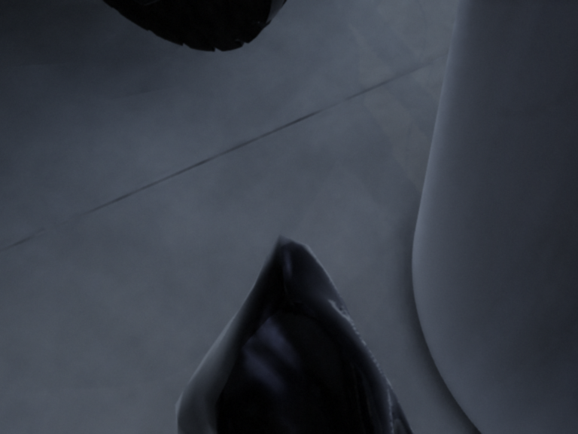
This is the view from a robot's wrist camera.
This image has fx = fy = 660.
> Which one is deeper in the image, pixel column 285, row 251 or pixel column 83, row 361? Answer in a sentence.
Out of pixel column 83, row 361 and pixel column 285, row 251, the one further from the camera is pixel column 83, row 361.
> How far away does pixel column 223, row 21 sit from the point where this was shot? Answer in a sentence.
Pixel column 223, row 21 lies at roughly 294 mm from the camera.
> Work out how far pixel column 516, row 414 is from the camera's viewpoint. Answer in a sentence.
In camera coordinates, pixel column 516, row 414 has a depth of 193 mm.
